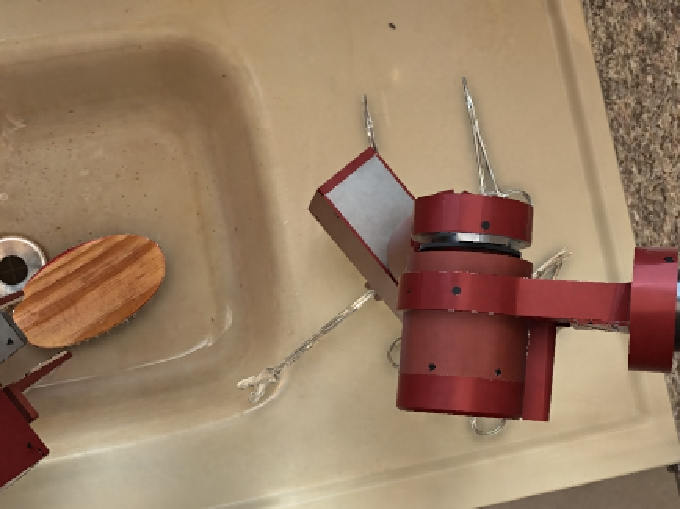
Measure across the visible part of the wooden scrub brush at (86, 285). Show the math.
Real size ≈ 7.5 cm
Edge pixels: (64, 251), (115, 327)
Apparent size = sqrt((115 - 64)^2 + (327 - 251)^2) = 92 px
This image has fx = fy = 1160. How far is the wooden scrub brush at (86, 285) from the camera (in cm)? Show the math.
Depth = focal length * real size / apparent size = 1160 * 7.5 / 92 = 94.6 cm
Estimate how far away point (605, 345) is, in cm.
93.6
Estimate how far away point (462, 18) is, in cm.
94.6
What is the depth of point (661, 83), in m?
0.95
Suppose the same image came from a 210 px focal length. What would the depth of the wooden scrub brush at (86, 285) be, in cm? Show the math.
Depth = focal length * real size / apparent size = 210 * 7.5 / 92 = 17.1 cm
